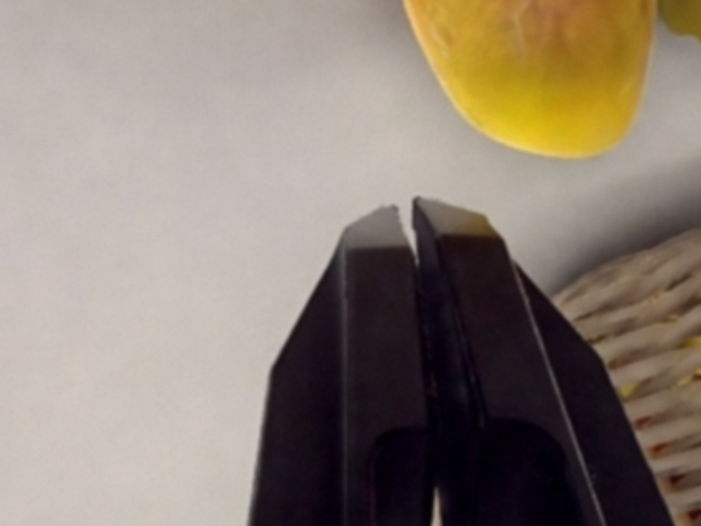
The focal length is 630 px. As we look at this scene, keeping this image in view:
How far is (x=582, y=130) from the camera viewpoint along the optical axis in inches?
5.10

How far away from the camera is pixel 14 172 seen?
17.5cm

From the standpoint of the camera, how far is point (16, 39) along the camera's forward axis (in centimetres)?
15.2

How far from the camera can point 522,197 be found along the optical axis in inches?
7.24

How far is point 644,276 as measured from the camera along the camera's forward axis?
179 millimetres

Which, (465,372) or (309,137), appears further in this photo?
(309,137)

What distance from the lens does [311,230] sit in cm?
18.9

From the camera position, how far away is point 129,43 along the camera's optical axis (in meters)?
0.15

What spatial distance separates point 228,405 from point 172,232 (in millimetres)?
74

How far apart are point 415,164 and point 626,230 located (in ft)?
0.23

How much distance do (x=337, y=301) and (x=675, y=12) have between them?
4.92 inches

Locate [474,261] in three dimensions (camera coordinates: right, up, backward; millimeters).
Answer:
(13, 1, -66)

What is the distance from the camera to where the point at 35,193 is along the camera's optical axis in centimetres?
17.9

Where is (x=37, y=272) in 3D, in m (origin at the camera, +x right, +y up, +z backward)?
(-0.096, -0.002, -0.195)

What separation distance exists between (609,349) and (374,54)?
97 mm

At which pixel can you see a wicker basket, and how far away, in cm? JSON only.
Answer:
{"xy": [621, 291], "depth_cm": 17.8}
